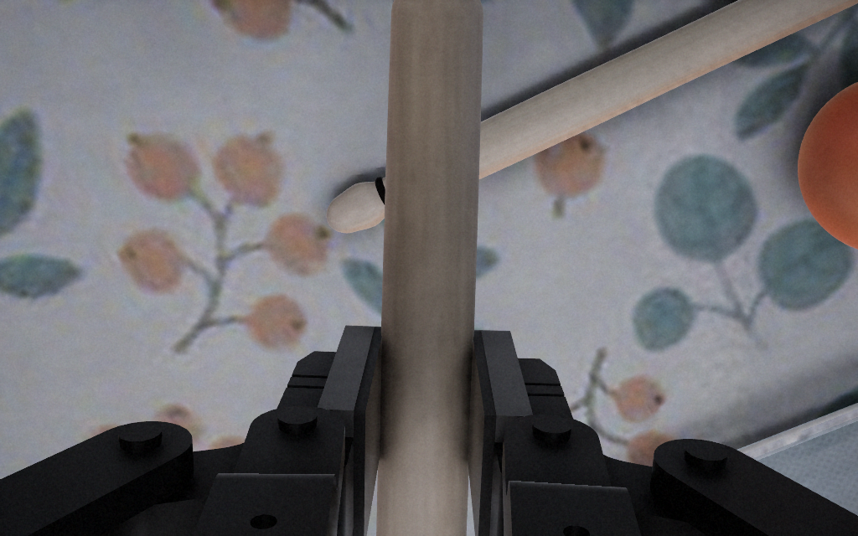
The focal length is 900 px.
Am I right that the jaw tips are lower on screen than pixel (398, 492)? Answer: No.
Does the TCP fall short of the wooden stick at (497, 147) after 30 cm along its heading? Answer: No
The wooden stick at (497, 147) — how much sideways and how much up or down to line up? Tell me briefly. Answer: About 1.9 cm to the right and 2.5 cm up.
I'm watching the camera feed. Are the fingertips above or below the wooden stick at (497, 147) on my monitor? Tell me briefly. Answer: The fingertips appear below the wooden stick at (497, 147) in the picture.
